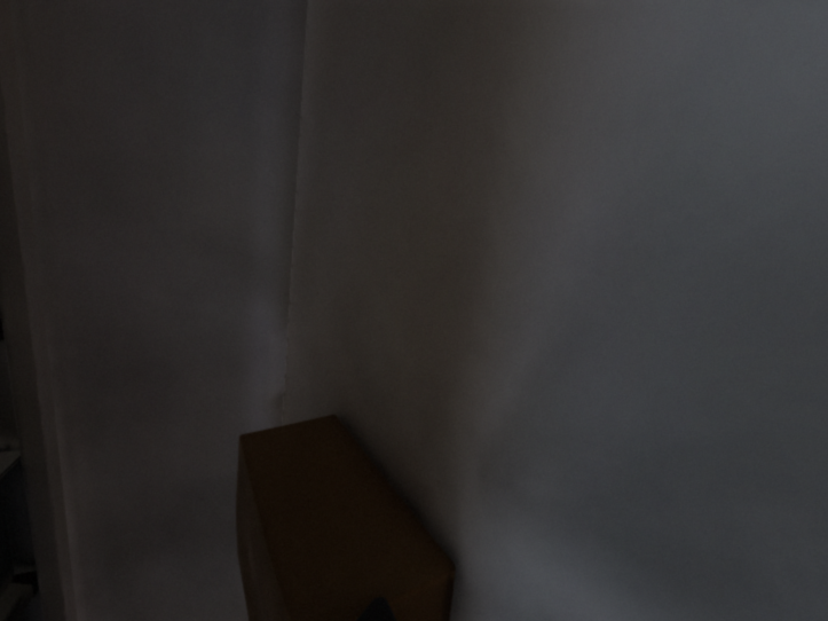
**Question:** how far left-right is the point at 255,558 relative to the hand
Measure in inches. Answer in JSON. Positive means left.
**Answer:** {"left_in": 3.0}

**Question:** How big is the gap between the gripper tips and the point at 293,588? Measure in inches. Answer in JSON.
**Answer:** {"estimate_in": 1.7}

**Question:** the 3d offset from hand to the point at 372,533 in hand frame
Measure in inches. Answer in JSON. Count left and down and forward as positive.
**Answer:** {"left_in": 0.3, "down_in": -0.1, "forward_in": 2.0}

